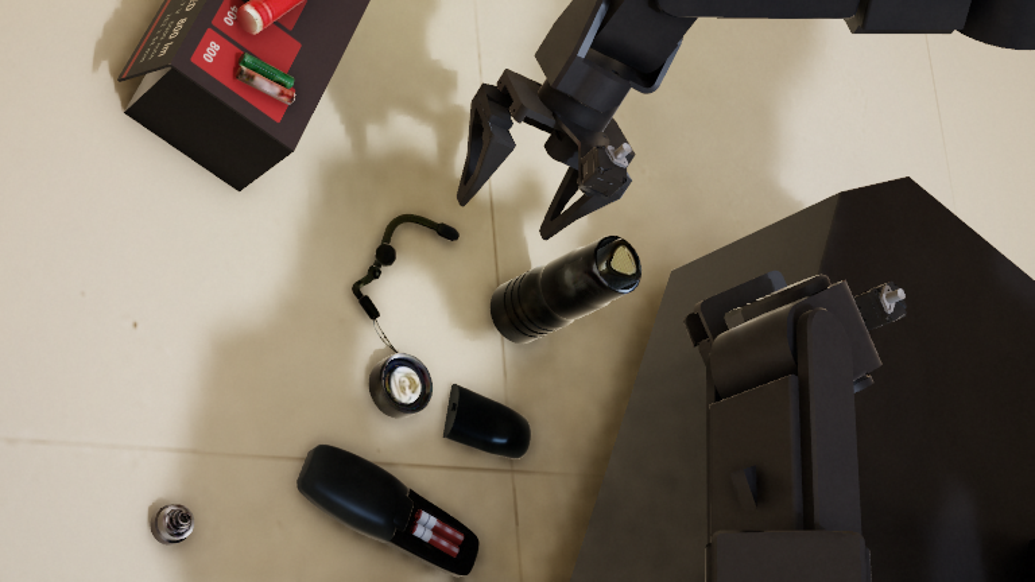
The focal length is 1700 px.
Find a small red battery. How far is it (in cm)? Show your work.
Location: (285, 93)
Edge pixels: (237, 71), (293, 99)
Size in the image = √((293 − 237)² + (99 − 71)²) = 63 px
Real size ≈ 4.6 cm
Depth = focal length × real size ÷ size in the image = 1700 × 4.6 ÷ 63 = 124.1 cm
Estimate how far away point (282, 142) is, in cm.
124.0
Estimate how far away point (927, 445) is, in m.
1.30
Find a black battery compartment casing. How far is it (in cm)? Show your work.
Location: (340, 495)
Edge pixels: (375, 540), (403, 483)
Size in the image = √((403 − 375)² + (540 − 483)²) = 64 px
Real size ≈ 4.8 cm
Depth = focal length × real size ÷ size in the image = 1700 × 4.8 ÷ 64 = 127.5 cm
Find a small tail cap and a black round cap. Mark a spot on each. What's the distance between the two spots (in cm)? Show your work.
Small tail cap: pixel (178, 528), depth ≈ 118.9 cm
Black round cap: pixel (388, 385), depth ≈ 132.0 cm
Gap in the image plane ≈ 16.5 cm
Depth gap = 132.0 − 118.9 = 13.1 cm
Total distance = √(gap in the image plane² + depth gap²) = √(16.5² + 13.1²) = 21.1 cm
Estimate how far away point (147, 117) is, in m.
1.27
